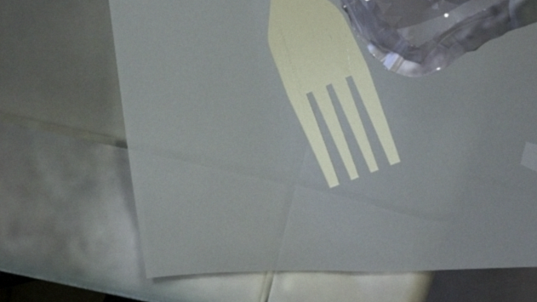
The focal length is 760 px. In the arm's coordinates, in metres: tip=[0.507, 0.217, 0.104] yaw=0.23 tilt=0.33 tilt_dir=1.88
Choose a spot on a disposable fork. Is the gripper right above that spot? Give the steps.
Disposable fork: at (319, 61)
Spot straight below the gripper: (279, 72)
Gap right in the picture ~ 0.012 m
Gap up in the picture ~ 0.003 m
Picture right, in the arm's axes = (cos(yaw), sin(yaw)) = (cos(0.23), sin(0.23)) = (0.974, 0.228)
Picture up, in the arm's axes = (-sin(yaw), cos(yaw)) = (-0.228, 0.974)
Move = gap right * picture right + gap up * picture up = 0.012 * (0.974, 0.228) + 0.003 * (-0.228, 0.974) = (0.011, 0.006) m
New position = tip + move = (0.507, 0.217) + (0.011, 0.006) = (0.518, 0.223) m
Length of the move = sqrt(0.011**2 + 0.006**2) = 0.013 m
Lined up (within 0.02 m)? 0.013 < 0.02, so yes
